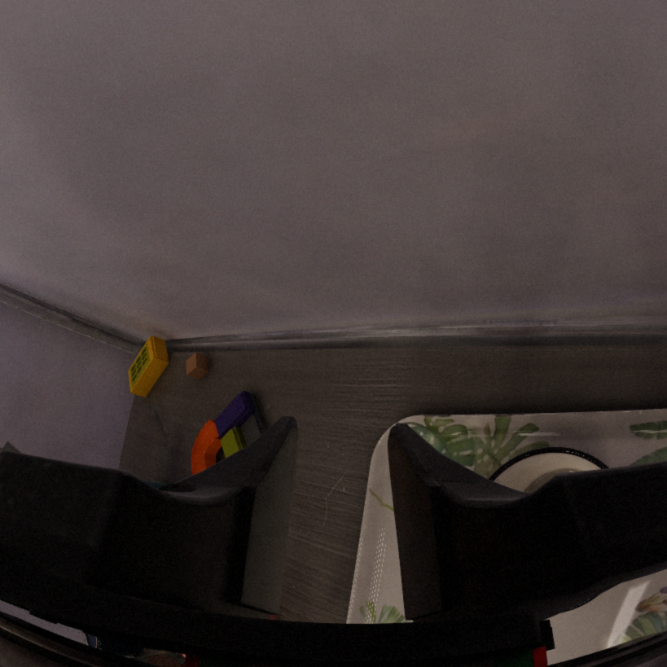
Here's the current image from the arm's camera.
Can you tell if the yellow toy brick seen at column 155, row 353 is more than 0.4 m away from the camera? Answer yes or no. yes
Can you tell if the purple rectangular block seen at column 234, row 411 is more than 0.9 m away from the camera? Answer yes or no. no
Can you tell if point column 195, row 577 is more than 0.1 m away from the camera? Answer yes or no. no
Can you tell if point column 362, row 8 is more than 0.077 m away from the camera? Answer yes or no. yes
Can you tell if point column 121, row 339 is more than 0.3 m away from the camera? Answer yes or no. yes
